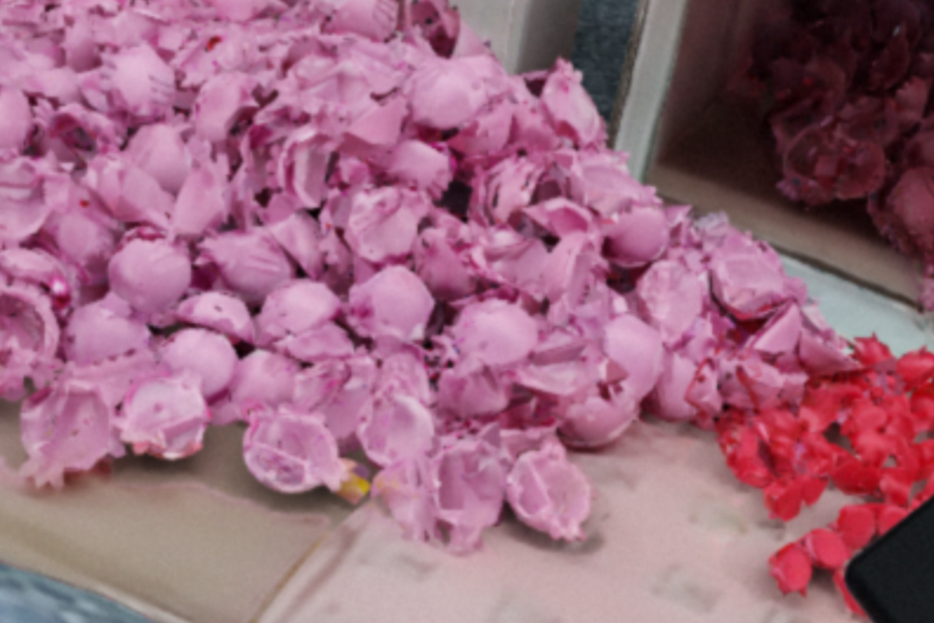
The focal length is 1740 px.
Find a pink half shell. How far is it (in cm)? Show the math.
Pixel: (166, 428)
Edge pixels: (123, 405), (211, 417)
Size in the image = sqrt((211 - 123)^2 + (417 - 405)^2) = 89 px
Actual size: about 2.8 cm
Depth = focal length * actual size / size in the image = 1740 * 2.8 / 89 = 54.7 cm
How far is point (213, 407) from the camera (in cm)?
55.9
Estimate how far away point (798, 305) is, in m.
0.62
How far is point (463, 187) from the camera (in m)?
0.63
